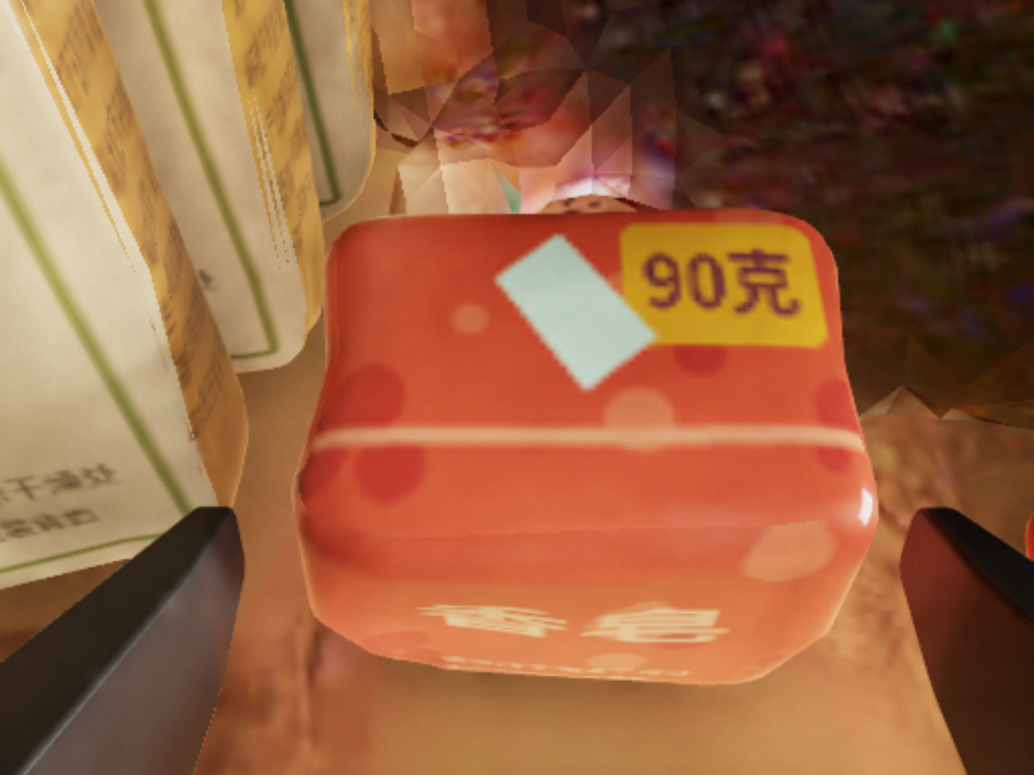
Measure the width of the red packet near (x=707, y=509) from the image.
61 mm
